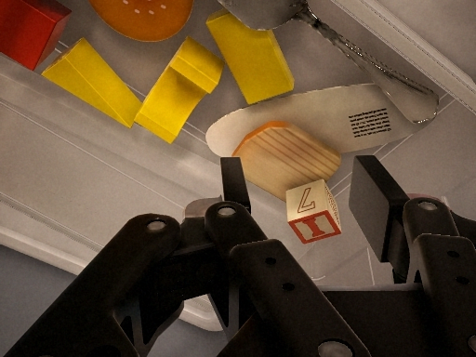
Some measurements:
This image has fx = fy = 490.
[INFO] forward gap from fingertips along the tool axis to the cake server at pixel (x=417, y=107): 4.9 inches
[INFO] jaw tips to the yellow wedge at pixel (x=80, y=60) forward along the tool axis: 6.2 inches
[INFO] fingertip distance (the spot at pixel (x=308, y=111)): 6.2 inches
